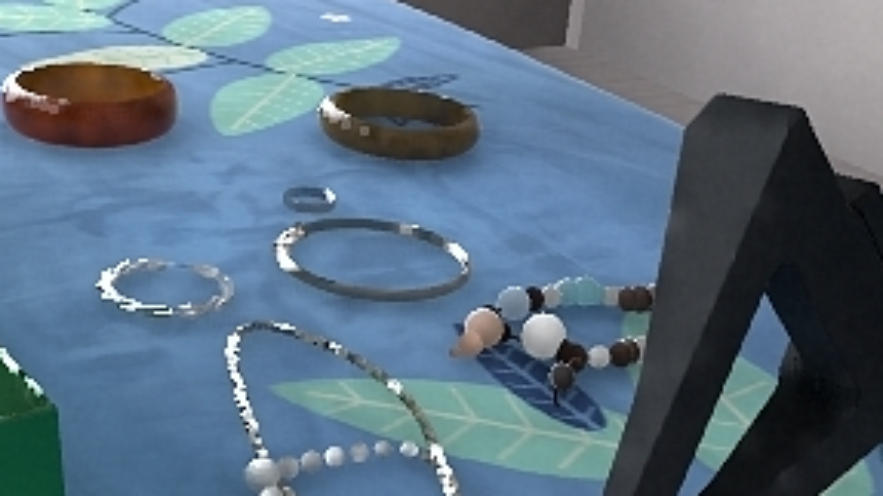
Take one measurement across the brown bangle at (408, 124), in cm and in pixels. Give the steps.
Actual size ~ 7.2 cm
Edge pixels: (317, 116), (479, 131)
Size in pixels = sqrt((479 - 317)**2 + (131 - 116)**2) = 163 px
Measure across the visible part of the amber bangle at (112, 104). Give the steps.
Actual size ~ 7.2 cm
Edge pixels: (0, 104), (177, 104)
Size in pixels = 177 - 0 = 177 px
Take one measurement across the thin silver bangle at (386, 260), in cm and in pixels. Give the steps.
Actual size ~ 7.0 cm
Edge pixels: (276, 260), (470, 260)
Size in pixels = 470 - 276 = 194 px
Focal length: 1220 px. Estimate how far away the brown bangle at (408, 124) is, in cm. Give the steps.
Distance = focal length * actual size / size in pixels = 1220 * 7.2 / 163 = 53.9 cm
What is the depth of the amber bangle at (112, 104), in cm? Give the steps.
Distance = focal length * actual size / size in pixels = 1220 * 7.2 / 177 = 49.6 cm
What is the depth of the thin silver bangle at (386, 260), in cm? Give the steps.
Distance = focal length * actual size / size in pixels = 1220 * 7.0 / 194 = 44.0 cm
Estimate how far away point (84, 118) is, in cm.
49.1
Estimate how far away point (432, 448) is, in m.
0.316
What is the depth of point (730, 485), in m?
0.192
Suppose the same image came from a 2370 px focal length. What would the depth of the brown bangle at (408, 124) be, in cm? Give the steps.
Distance = focal length * actual size / size in pixels = 2370 * 7.2 / 163 = 104.7 cm
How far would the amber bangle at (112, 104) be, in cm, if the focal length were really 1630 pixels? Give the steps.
Distance = focal length * actual size / size in pixels = 1630 * 7.2 / 177 = 66.3 cm
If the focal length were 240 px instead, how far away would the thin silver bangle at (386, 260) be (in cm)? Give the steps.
Distance = focal length * actual size / size in pixels = 240 * 7.0 / 194 = 8.7 cm
